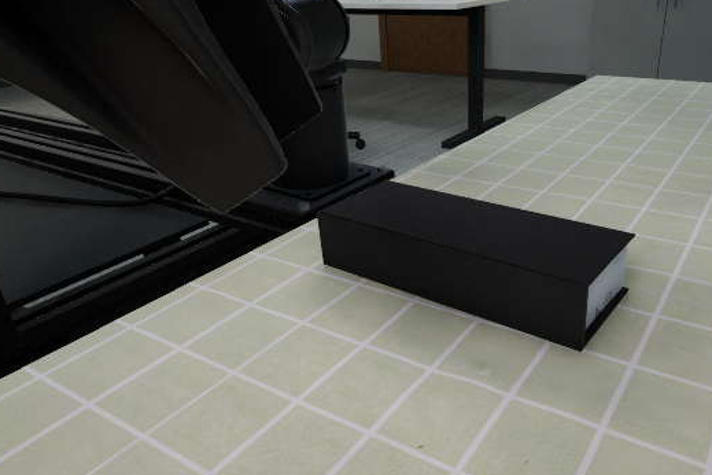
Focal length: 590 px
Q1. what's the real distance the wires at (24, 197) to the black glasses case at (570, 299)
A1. 0.583 m

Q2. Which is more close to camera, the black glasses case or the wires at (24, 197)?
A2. The black glasses case

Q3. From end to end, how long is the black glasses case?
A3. 0.179 m

